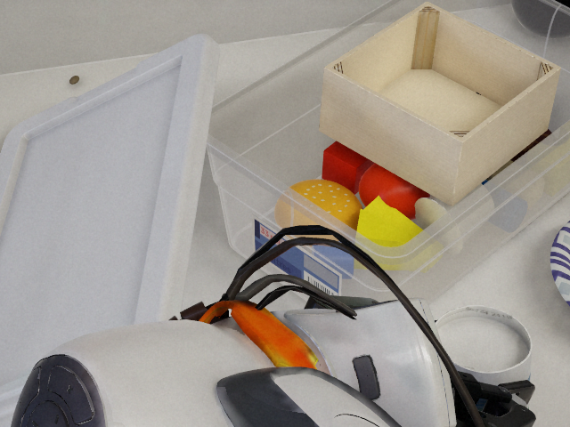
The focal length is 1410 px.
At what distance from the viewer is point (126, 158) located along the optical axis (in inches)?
40.26

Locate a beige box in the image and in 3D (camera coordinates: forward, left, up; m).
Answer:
(406,121), at (1.038, -0.090, 0.068)

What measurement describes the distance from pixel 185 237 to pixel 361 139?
0.221 m

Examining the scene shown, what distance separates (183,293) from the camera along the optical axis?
0.881 m

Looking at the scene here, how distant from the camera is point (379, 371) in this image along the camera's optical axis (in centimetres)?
64.5

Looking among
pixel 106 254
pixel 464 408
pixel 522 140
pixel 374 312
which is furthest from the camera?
pixel 522 140

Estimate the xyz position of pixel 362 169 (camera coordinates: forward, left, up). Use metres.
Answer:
(1.118, -0.061, 0.035)

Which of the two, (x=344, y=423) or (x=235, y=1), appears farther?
(x=235, y=1)

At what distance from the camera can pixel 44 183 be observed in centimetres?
106.7

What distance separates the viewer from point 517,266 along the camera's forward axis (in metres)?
1.081

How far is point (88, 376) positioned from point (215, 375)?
58 millimetres

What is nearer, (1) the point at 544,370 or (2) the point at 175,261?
(2) the point at 175,261

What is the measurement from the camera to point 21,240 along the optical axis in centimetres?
102.8

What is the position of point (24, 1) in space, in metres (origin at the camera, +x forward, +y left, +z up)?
(1.188, 0.219, 0.179)

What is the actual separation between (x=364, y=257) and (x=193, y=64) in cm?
46.6

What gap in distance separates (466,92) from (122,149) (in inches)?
11.72

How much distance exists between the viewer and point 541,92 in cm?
108.0

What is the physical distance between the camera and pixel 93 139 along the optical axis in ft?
3.515
